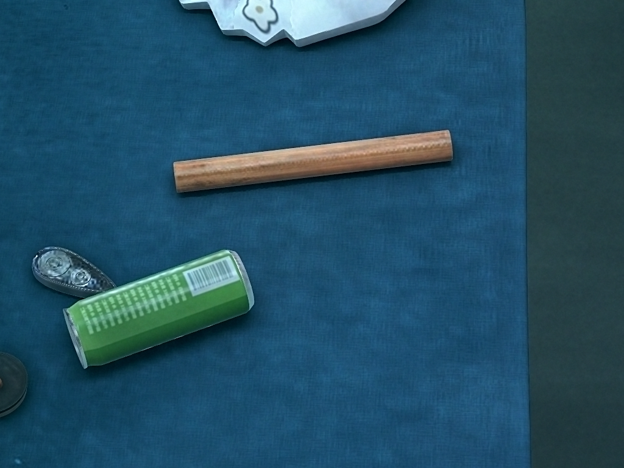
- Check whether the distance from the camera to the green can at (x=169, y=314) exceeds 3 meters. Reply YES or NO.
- NO.
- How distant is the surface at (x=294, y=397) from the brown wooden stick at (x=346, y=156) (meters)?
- Around 0.23 meters, point to point.
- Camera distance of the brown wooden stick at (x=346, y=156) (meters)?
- 1.64 meters.
